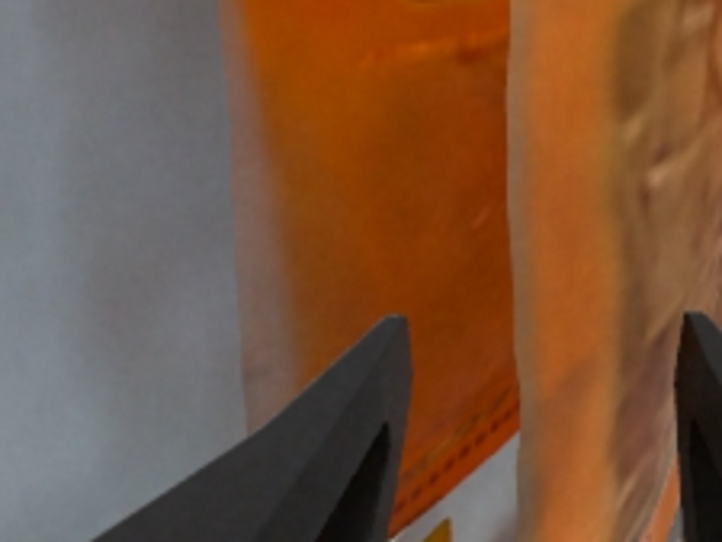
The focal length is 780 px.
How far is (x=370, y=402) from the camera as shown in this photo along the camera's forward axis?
0.098 m

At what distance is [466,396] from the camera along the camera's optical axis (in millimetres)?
220

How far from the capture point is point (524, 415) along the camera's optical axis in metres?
0.118

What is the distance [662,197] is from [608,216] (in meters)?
0.017

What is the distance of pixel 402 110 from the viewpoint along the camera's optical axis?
0.492 ft

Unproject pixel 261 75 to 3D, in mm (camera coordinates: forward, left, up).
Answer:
(129, 15, 31)

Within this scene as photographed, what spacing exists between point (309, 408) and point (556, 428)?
2.07 inches

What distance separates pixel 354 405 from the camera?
0.092 m

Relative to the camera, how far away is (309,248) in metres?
0.153

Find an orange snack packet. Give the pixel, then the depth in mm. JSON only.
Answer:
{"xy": [630, 216], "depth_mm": 117}

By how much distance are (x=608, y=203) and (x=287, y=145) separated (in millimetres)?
57

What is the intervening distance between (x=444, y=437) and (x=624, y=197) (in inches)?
4.89

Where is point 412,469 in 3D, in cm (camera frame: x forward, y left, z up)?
(21.8, -1.5, -5.2)

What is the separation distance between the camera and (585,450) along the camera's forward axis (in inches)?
5.32

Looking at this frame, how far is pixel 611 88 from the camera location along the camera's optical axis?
4.03 inches
